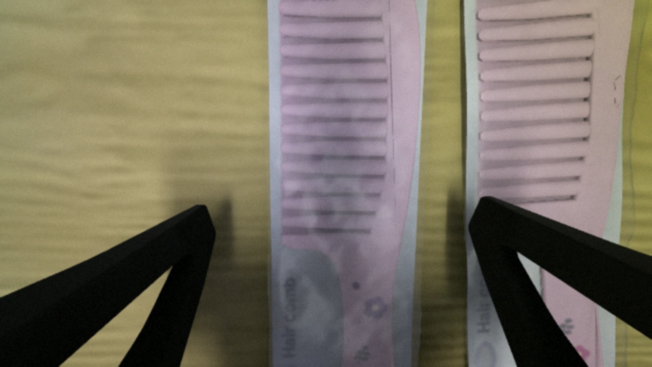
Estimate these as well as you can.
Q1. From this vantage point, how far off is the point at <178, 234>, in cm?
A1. roughly 6.6 cm

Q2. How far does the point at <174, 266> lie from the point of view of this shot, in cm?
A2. roughly 7.3 cm

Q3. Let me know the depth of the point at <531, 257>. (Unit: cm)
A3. roughly 6.1 cm

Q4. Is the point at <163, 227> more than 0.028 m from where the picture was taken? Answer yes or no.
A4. yes

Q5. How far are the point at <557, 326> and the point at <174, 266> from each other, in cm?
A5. roughly 10.2 cm

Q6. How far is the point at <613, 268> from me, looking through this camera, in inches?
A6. roughly 1.7 in

